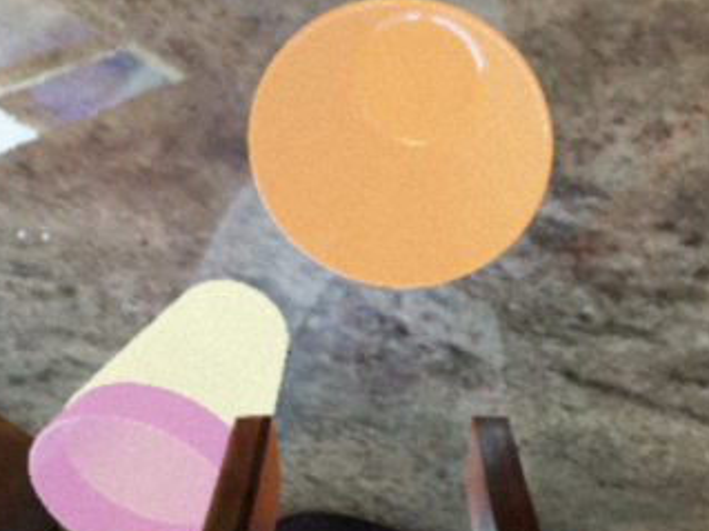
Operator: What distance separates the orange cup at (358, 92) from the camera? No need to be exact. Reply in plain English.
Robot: The orange cup at (358, 92) sits about 22 cm away.
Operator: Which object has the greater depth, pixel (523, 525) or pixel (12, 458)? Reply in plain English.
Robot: Probably pixel (12, 458).
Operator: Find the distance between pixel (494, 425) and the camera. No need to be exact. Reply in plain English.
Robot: Roughly 11 cm.
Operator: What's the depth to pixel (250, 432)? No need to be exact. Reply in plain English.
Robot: 11 cm from the camera.
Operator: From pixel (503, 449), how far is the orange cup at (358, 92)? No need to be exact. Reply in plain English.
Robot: Around 16 cm.
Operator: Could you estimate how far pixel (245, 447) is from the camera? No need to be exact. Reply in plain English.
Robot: Roughly 11 cm.
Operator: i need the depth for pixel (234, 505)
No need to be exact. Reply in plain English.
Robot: 10 cm from the camera.
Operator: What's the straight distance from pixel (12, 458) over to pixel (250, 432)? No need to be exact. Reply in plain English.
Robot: My estimate is 32 cm.
